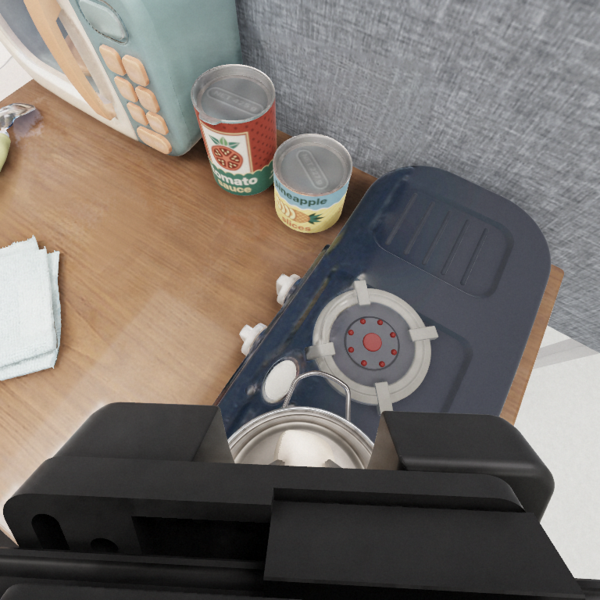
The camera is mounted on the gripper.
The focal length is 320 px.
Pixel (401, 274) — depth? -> around 24.1 centimeters
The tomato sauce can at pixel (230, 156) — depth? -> around 27.1 centimeters
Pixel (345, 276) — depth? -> around 24.2 centimeters
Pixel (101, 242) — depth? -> around 29.2 centimeters
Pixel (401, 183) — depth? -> around 27.3 centimeters
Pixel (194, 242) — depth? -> around 29.6 centimeters
